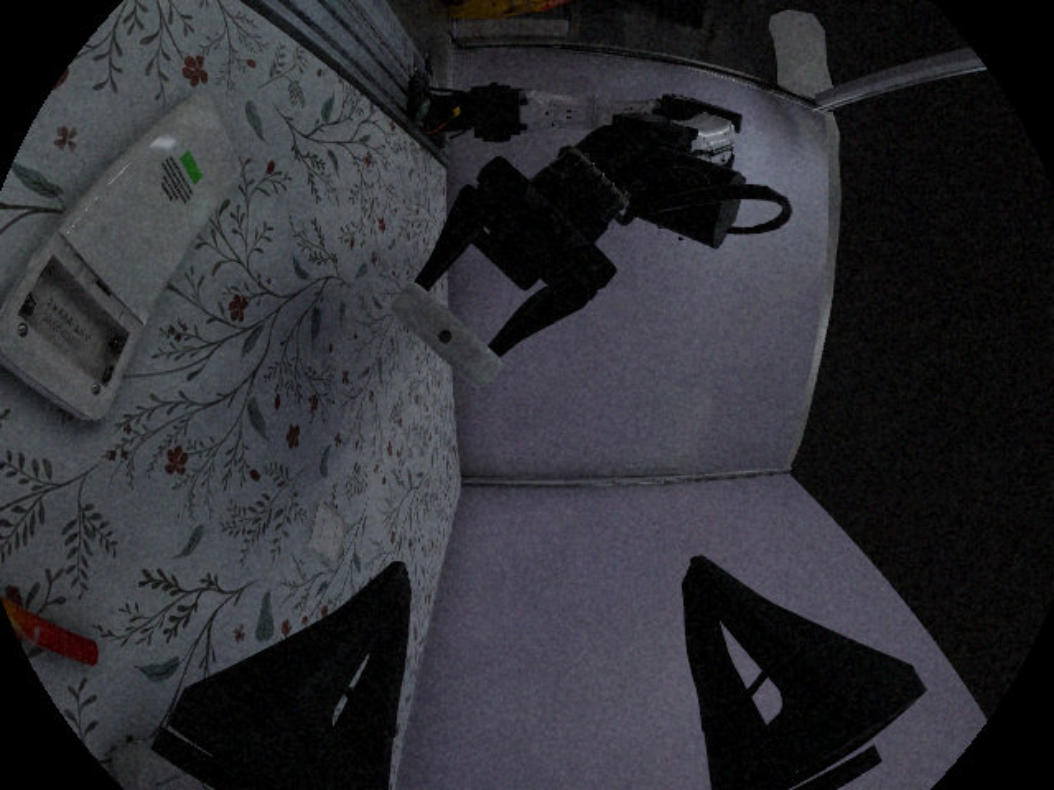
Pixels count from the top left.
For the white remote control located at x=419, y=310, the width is sixteen millimetres.
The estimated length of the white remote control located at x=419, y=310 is fifty-three millimetres.
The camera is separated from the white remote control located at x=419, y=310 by one hundred forty-six millimetres.
